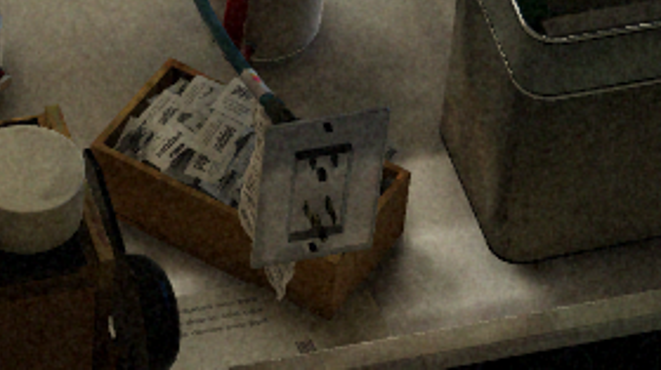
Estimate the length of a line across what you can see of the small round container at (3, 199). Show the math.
Real span ≈ 7.3 cm
Edges: (20, 253), (28, 125)
Span in pixels = √((28 - 20)² + (253 - 125)²) = 128 px
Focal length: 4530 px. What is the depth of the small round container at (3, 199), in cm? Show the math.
Depth = focal length · real span / span in pixels = 4530 · 7.3 / 128 = 258.4 cm
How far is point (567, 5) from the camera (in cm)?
259.4
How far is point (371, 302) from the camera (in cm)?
272.2
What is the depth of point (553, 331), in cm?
259.2
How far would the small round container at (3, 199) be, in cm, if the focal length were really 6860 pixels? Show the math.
Depth = focal length · real span / span in pixels = 6860 · 7.3 / 128 = 391.2 cm
